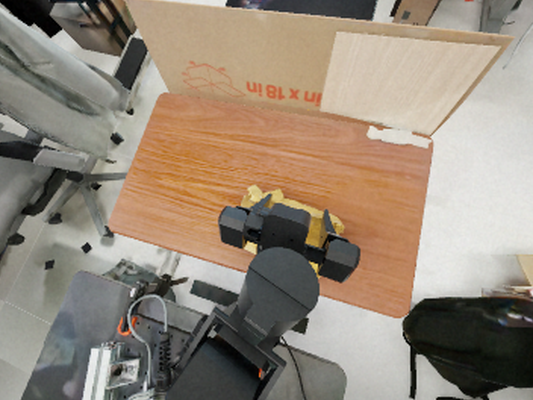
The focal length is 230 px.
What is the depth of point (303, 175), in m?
0.448
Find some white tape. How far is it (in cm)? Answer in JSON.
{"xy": [386, 137], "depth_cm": 43.8}
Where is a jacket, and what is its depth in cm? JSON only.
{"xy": [65, 109], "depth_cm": 81.8}
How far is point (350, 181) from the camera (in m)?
0.433
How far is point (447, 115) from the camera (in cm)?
39.7
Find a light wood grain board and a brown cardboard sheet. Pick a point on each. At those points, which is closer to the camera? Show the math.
Light wood grain board: pixel (395, 87), depth: about 38.4 cm
Brown cardboard sheet: pixel (211, 62), depth: about 45.8 cm
Compare the depths: 38.4 < 45.8
Closer: light wood grain board
